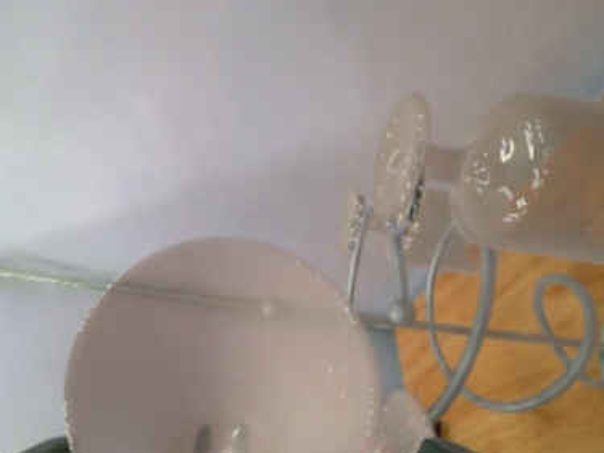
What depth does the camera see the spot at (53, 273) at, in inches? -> Approximately 28.4 inches.
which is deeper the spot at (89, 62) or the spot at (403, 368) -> The spot at (403, 368).
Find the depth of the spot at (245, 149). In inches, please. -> Approximately 19.7 inches.
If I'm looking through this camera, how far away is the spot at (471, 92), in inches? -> Approximately 18.0 inches.
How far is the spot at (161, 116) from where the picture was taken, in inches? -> Approximately 18.0 inches.
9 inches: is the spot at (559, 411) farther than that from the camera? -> Yep.
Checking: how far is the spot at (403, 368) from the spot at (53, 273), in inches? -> Approximately 28.8 inches.
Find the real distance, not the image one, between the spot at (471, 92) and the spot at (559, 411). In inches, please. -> Approximately 13.2 inches.
